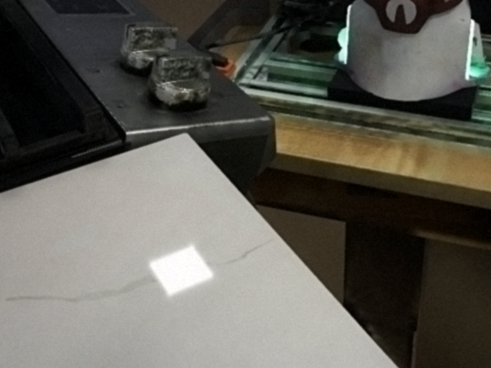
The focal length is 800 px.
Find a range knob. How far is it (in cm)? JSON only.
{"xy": [170, 71], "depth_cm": 65.3}
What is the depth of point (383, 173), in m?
0.901
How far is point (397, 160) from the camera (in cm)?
91.7
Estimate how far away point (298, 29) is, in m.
1.141
